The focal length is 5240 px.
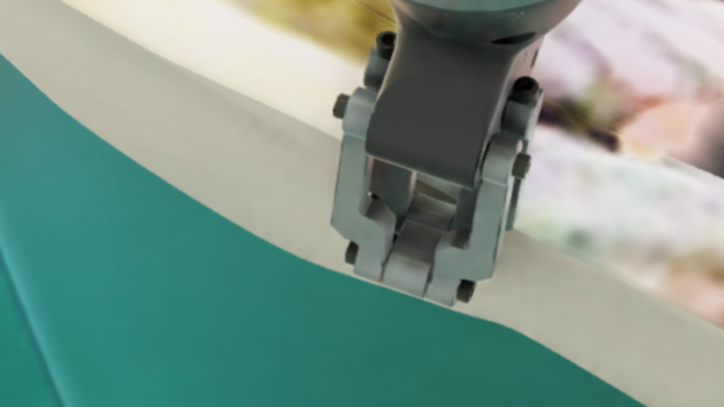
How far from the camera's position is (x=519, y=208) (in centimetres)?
111.5

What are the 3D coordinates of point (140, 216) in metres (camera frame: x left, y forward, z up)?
(0.059, 1.388, -0.004)

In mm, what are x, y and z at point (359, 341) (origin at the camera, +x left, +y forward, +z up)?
(1, 1382, -36)

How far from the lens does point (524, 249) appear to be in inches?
44.99

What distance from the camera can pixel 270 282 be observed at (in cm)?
138.5

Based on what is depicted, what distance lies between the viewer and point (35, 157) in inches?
54.75

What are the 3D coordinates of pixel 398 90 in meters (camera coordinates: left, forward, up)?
(-0.007, 1.075, 0.023)

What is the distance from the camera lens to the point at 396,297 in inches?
54.48

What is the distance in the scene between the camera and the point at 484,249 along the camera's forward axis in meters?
1.102

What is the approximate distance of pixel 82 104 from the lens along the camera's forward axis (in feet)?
3.866

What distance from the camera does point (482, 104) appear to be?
107.2 centimetres

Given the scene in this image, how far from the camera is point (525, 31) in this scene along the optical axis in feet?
3.474

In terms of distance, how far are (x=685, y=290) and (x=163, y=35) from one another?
0.127 metres
